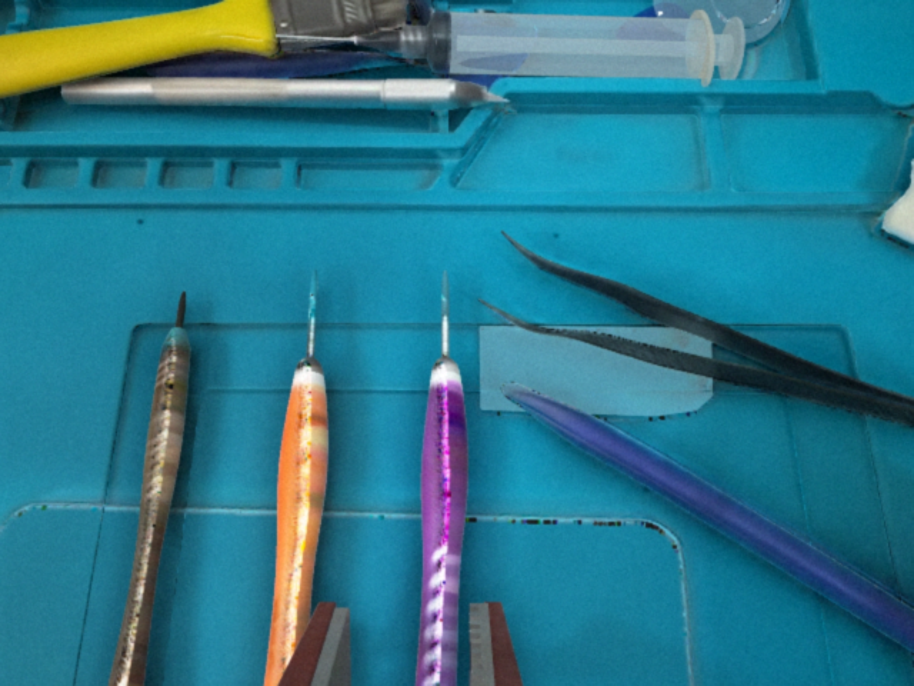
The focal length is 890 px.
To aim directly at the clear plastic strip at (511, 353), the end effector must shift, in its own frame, up.
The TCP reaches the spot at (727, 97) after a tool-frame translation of 91 millimetres right, 127 millimetres up and 91 millimetres forward.
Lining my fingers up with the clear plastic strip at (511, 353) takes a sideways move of 25 millimetres right.
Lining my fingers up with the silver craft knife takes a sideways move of 44 millimetres left.
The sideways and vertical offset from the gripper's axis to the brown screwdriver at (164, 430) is 62 millimetres left and 40 millimetres up.
